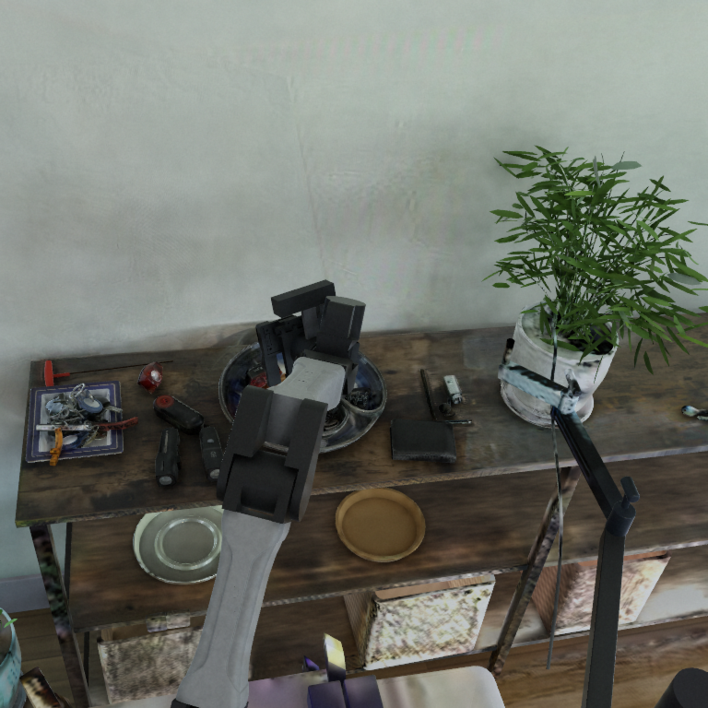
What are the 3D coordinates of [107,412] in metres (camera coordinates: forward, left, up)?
(1.355, 0.403, -0.096)

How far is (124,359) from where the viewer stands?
4.850 ft

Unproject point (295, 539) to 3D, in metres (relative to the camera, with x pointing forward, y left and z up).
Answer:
(1.621, 0.114, -0.363)

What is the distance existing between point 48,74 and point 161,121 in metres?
0.17

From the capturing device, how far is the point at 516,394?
57.15 inches

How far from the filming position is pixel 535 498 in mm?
1759

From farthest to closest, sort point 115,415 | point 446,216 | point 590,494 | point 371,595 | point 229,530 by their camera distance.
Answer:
point 590,494, point 371,595, point 446,216, point 115,415, point 229,530

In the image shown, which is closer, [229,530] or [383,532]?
[229,530]

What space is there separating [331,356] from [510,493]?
2.659 feet

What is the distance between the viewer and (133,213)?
132.6cm

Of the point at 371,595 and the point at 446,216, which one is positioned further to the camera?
the point at 371,595

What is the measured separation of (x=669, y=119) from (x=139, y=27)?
2.931 feet

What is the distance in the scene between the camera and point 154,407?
4.481ft

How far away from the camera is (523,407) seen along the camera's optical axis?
1.46 metres

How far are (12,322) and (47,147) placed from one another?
0.34 meters

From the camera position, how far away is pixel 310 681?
104.0cm

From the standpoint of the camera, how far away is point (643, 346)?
164.6 cm
